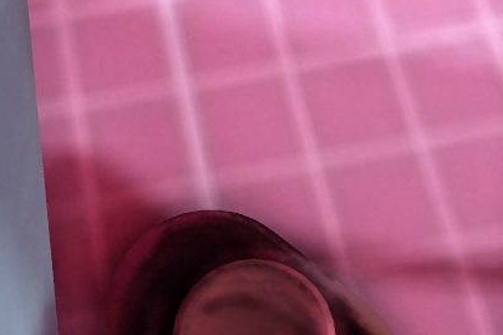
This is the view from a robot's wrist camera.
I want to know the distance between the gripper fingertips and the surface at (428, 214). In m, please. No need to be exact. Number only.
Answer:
0.03
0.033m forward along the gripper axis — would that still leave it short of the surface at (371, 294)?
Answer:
Nope
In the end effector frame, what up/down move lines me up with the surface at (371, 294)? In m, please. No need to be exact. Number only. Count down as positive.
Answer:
0.02
